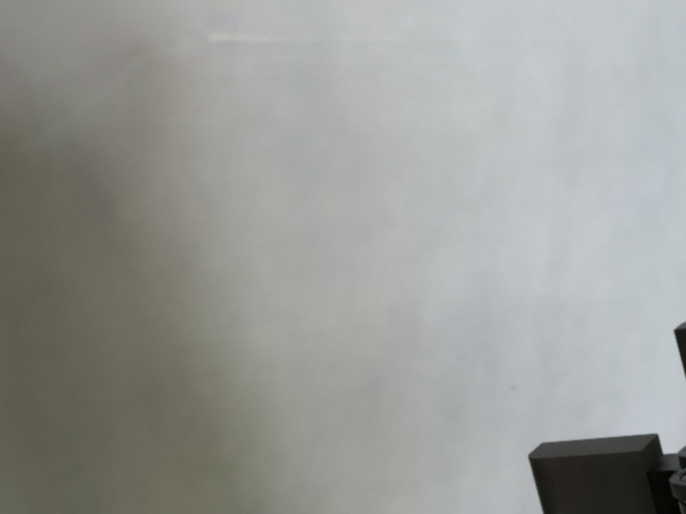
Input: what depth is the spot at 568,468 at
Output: 151 mm
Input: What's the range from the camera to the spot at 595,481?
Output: 149 mm
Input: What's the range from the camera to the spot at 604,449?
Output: 149 mm
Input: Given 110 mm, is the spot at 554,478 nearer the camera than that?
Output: no
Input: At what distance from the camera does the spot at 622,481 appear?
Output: 147 mm
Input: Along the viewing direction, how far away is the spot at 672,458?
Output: 148 mm
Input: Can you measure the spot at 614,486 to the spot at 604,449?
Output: 5 mm
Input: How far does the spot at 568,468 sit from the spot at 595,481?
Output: 4 mm
